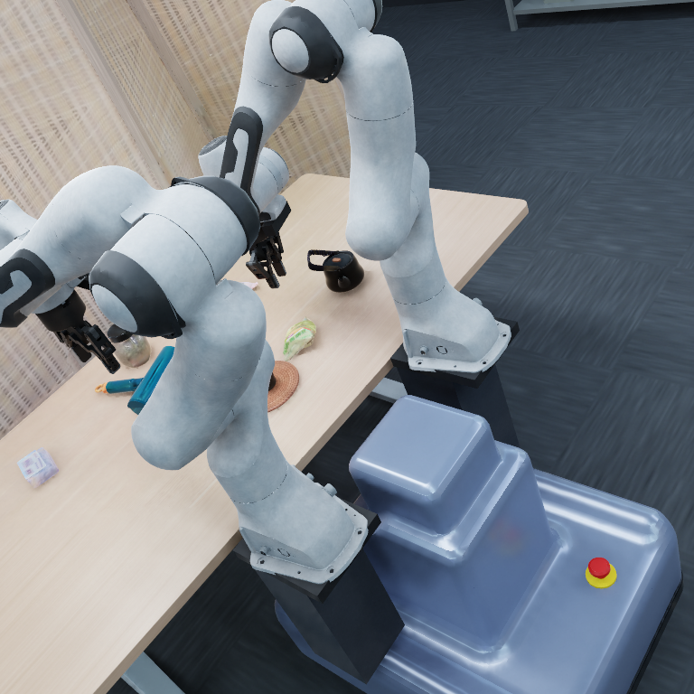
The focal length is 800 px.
Can you estimate how far the purple box at (x=41, y=471) is from the black kettle at (x=355, y=275)? Answer in a sentence.
Answer: The straight-line distance between the black kettle at (x=355, y=275) and the purple box at (x=41, y=471) is 0.82 m.
Which is nearer in depth, the spot at (x=255, y=621) or the green snack bag at (x=303, y=335)? Answer in a sentence.
Answer: Of the spot at (x=255, y=621) and the green snack bag at (x=303, y=335), the camera is closer to the green snack bag at (x=303, y=335).
Is the black kettle at (x=355, y=275) in front of the spot at (x=334, y=590), as seen from the camera?
Answer: no
Where along the depth axis is the purple box at (x=41, y=471), counting from the camera? Answer in a sentence.
Answer: The purple box at (x=41, y=471) sits 1.73 m from the camera.
Between the spot at (x=592, y=211) and the green snack bag at (x=303, y=335), how far is it? Answer in a sentence.
Answer: distance from the green snack bag at (x=303, y=335) to the spot at (x=592, y=211) is roughly 1.68 m
Depth estimate for the spot at (x=592, y=211), please. Answer in a sentence.
Answer: In camera coordinates, the spot at (x=592, y=211) has a depth of 2.99 m.
In this picture, how far from the camera is the spot at (x=89, y=233)? Answer in a sentence.
Answer: The distance from the camera to the spot at (x=89, y=233) comes out to 0.91 m.
